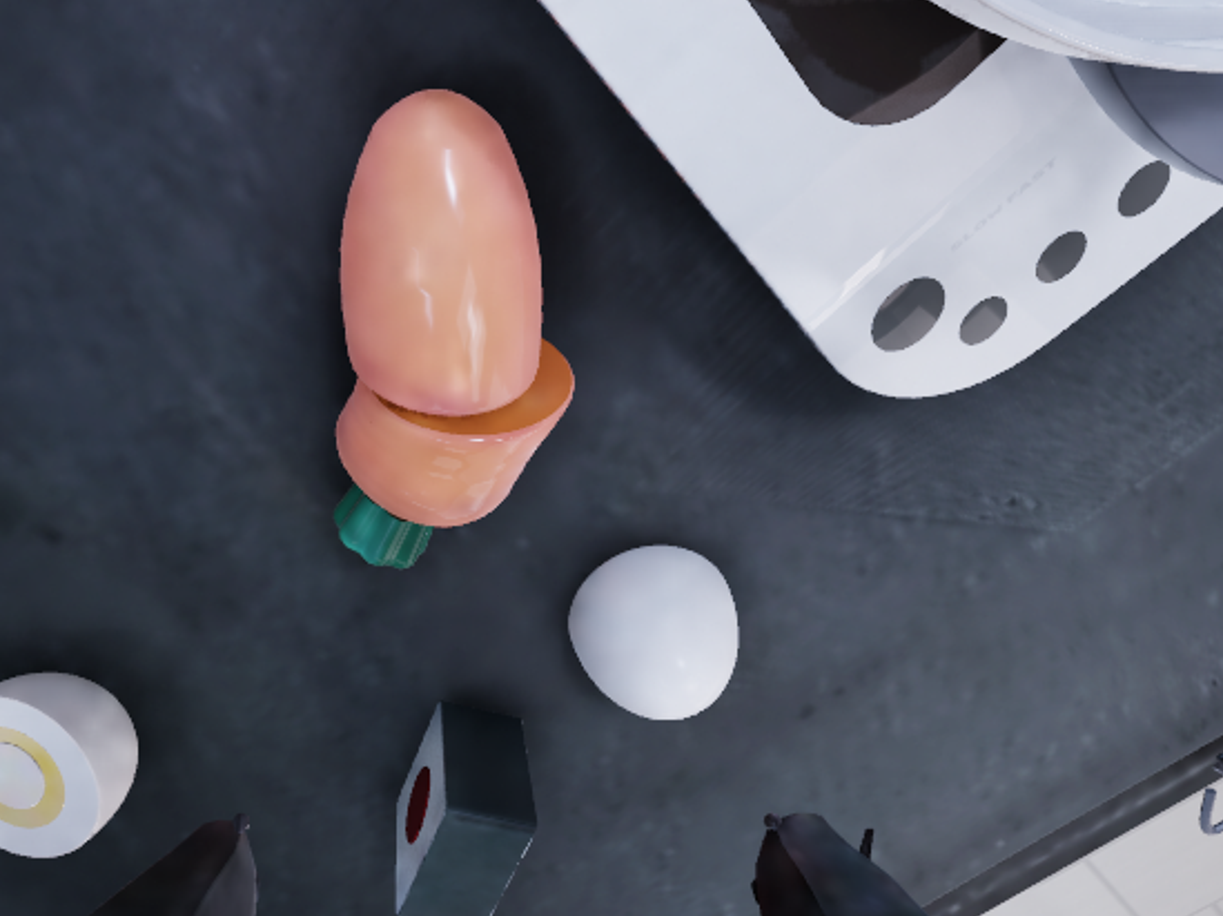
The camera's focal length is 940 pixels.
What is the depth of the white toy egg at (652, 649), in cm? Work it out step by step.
Physical span ≈ 3.7 cm
Edges: (652, 546), (652, 717)
Span in pixels = 717 - 546 = 171 px
Depth = focal length · physical span / span in pixels = 940 · 3.7 / 171 = 20.3 cm
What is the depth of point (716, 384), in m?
0.19
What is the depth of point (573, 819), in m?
0.25
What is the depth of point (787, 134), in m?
0.13
